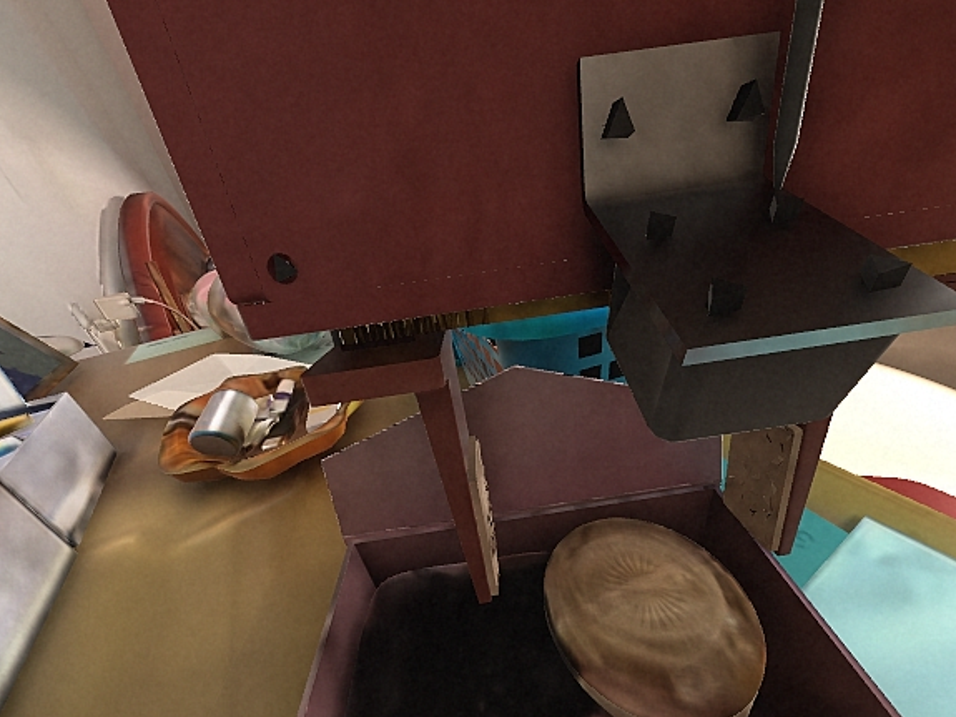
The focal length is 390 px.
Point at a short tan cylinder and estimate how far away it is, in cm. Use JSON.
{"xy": [625, 641], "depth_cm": 11.0}
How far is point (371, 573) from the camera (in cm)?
15.5
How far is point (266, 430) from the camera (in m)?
0.307
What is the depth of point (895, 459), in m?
1.176
